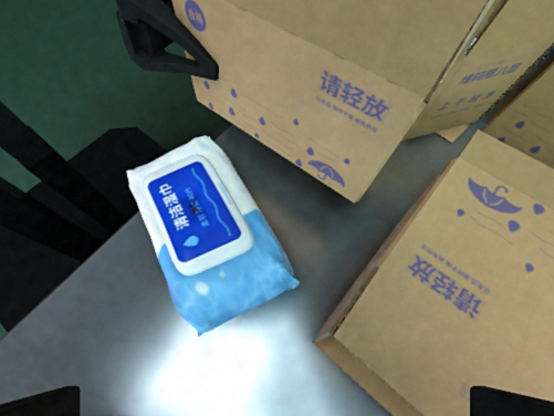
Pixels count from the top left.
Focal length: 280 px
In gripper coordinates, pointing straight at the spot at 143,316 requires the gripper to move down.
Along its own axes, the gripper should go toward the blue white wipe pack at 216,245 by 3.2 centimetres left and 2.6 centimetres up.
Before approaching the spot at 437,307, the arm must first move 9.2 centimetres right and 0.0 centimetres up.
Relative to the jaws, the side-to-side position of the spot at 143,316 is 9.5 centimetres left.
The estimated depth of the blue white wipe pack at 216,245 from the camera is 20.8 centimetres.
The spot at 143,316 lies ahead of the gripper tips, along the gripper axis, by 16.2 centimetres.
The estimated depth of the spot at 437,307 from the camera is 14.9 centimetres.
